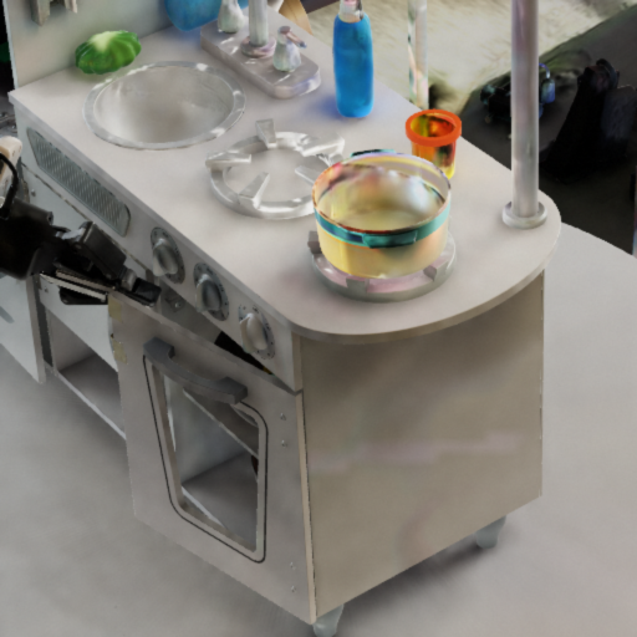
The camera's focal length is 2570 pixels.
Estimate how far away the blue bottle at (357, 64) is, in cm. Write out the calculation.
Physical span ≈ 3.9 cm
Edges: (333, 65), (373, 64)
Span in the image = √((373 − 333)² + (65 − 64)²) = 40 px
Depth = focal length × physical span / span in the image = 2570 × 3.9 / 40 = 250.6 cm
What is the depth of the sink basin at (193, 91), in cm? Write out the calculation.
Physical span ≈ 16.6 cm
Edges: (83, 106), (246, 106)
Span in the image = 246 − 83 = 163 px
Depth = focal length × physical span / span in the image = 2570 × 16.6 / 163 = 261.7 cm
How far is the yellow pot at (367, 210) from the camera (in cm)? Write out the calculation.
Physical span ≈ 12.0 cm
Edges: (315, 213), (449, 213)
Span in the image = 449 − 315 = 134 px
Depth = focal length × physical span / span in the image = 2570 × 12.0 / 134 = 230.1 cm
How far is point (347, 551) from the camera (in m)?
2.533
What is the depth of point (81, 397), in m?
2.843
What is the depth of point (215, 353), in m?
2.429
